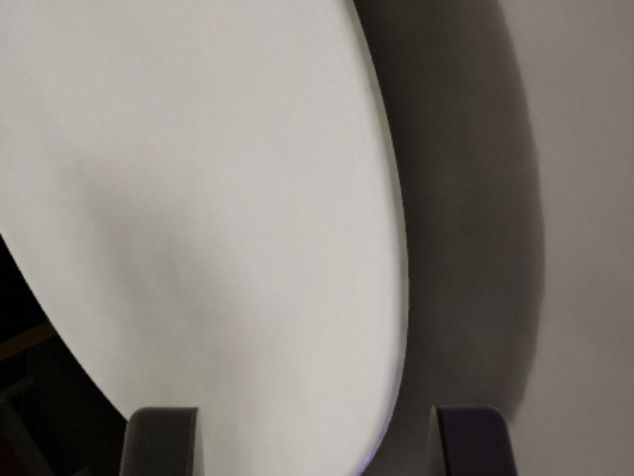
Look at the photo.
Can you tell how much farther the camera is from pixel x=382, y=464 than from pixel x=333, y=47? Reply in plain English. by 5.0 centimeters
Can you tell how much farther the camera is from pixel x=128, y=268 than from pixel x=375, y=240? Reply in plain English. by 7.1 centimeters
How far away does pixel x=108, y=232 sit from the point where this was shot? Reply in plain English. Around 19.4 centimeters.
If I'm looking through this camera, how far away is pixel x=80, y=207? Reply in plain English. Roughly 20.0 centimeters from the viewpoint.
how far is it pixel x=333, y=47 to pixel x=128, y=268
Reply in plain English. My estimate is 9.0 centimeters.
